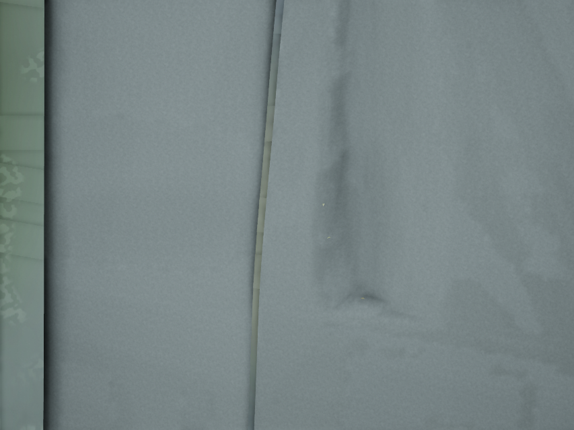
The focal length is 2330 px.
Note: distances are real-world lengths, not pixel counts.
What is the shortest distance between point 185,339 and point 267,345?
11.9 cm

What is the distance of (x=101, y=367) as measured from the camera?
10.427 ft

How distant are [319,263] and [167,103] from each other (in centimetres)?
28.6

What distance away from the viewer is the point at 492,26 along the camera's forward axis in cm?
284.5

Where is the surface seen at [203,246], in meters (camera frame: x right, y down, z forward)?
(-0.110, 0.041, 3.070)

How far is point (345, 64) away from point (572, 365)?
478mm

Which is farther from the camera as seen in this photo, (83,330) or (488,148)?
(83,330)

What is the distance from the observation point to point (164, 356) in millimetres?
3142

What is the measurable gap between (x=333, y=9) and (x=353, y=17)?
2.9 cm

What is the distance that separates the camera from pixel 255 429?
312.6cm

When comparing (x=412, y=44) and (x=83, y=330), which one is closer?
(x=412, y=44)

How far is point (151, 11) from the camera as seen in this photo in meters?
2.976

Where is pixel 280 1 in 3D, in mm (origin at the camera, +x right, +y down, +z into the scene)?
(-8, -267, 2915)

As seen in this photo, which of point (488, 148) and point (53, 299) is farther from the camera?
point (53, 299)

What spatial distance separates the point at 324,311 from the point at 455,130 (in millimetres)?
316

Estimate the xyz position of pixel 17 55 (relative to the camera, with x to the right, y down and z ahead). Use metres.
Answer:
(-0.350, -0.208, 3.034)

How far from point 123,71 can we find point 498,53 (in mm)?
496

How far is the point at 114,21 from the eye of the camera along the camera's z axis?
2993 mm

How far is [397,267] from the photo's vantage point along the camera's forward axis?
118.06 inches

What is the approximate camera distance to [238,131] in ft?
9.812

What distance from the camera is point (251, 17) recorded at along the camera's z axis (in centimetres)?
294.2
